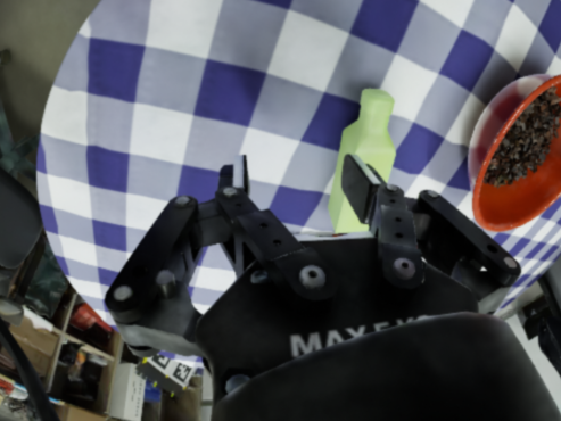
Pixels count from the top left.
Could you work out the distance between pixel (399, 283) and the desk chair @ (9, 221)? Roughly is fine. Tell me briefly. The vector from pixel (399, 283) to the desk chair @ (9, 221) has a length of 88cm.
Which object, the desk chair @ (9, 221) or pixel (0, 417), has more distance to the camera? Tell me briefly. Of the two, the desk chair @ (9, 221) and pixel (0, 417), the farther is pixel (0, 417).
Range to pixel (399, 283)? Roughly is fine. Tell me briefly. The distance from the camera to pixel (399, 283) is 7cm.
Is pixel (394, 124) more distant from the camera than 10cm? yes
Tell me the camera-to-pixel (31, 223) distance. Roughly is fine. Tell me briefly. From where the picture was taken, pixel (31, 223) is about 60cm away.
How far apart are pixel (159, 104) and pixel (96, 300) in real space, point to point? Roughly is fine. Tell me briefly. The estimated distance from pixel (96, 300) to pixel (159, 104) is 33cm.
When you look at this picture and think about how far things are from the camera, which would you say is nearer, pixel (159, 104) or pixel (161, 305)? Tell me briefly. Measured from the camera, the closer of pixel (159, 104) and pixel (161, 305) is pixel (161, 305).
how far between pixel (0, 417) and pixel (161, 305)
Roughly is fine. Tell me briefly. The distance separating pixel (0, 417) and pixel (161, 305) is roughly 182cm.
